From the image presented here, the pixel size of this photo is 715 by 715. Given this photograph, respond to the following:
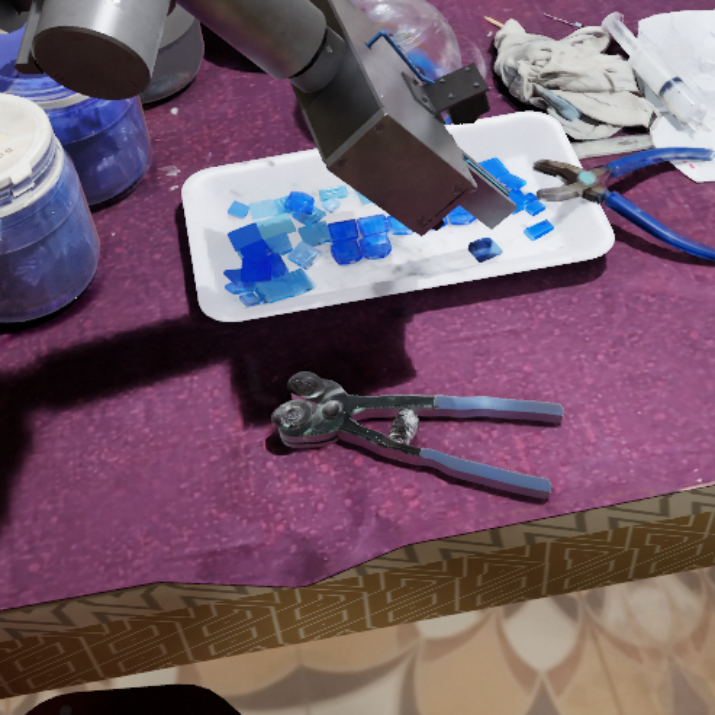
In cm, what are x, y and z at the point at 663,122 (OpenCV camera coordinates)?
(23.0, -17.6, 85.9)

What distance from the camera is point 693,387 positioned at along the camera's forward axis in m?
0.698

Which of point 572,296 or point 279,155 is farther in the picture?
point 279,155

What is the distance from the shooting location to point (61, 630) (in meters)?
0.656

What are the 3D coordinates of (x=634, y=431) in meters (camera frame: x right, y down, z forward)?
(0.165, 0.044, 0.679)

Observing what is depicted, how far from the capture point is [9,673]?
683mm

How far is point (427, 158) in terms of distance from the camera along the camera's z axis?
2.002 feet

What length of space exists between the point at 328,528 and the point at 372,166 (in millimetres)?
206

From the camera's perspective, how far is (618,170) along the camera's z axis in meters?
0.794

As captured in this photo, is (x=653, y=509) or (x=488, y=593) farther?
(x=488, y=593)

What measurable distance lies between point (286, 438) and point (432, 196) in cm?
17.1

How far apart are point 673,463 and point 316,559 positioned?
0.705 ft

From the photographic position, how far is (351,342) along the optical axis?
0.740 m

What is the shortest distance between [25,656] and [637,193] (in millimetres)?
515

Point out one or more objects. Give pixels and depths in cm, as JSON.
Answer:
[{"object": "plastic syringe", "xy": [650, 64], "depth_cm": 87.0}, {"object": "white foam tray", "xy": [205, 232], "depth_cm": 79.2}]

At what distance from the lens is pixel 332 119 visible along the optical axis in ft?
1.997

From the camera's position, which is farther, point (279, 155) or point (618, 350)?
point (279, 155)

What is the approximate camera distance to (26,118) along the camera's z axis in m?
0.728
